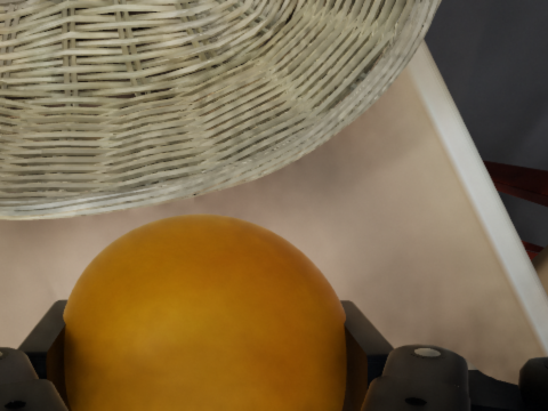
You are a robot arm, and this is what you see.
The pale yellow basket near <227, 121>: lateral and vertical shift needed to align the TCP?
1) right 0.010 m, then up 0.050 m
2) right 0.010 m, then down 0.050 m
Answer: 1)
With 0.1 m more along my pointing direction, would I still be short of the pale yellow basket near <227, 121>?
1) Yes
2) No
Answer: 2)
